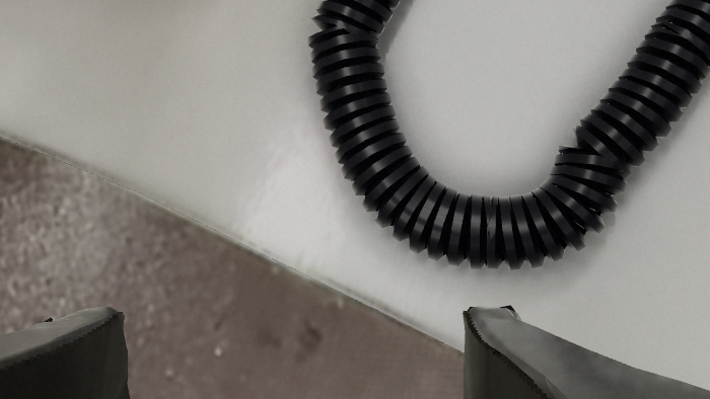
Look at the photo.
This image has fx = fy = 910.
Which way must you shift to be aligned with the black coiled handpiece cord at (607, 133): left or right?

Right

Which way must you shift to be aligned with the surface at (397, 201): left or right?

Right

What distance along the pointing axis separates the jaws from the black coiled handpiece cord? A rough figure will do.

Around 4in

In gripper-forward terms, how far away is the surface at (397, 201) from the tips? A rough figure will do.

Around 4in

